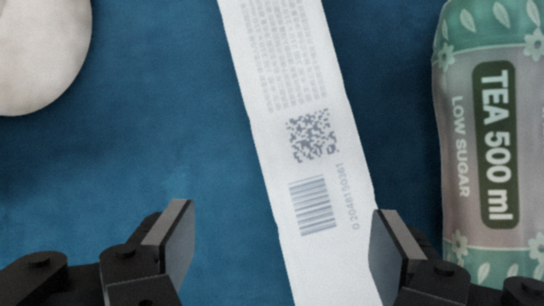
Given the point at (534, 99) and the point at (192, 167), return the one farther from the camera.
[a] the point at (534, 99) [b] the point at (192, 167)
[b]
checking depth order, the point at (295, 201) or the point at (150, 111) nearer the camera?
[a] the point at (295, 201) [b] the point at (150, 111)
[a]
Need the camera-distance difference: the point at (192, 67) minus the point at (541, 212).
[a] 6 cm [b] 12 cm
[a]
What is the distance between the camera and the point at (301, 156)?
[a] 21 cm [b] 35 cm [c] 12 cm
[a]
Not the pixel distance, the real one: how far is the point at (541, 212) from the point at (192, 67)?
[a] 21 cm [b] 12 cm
[a]
